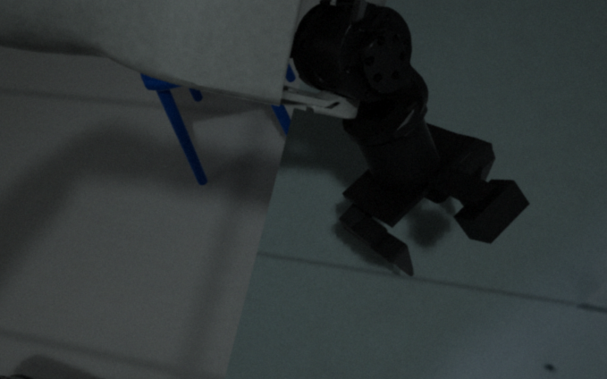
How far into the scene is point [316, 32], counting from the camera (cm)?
approximately 33.1 centimetres
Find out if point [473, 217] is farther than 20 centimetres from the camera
yep
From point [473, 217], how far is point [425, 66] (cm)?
approximately 37.1 centimetres
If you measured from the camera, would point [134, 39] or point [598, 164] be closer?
point [134, 39]
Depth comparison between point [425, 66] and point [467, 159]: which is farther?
point [425, 66]
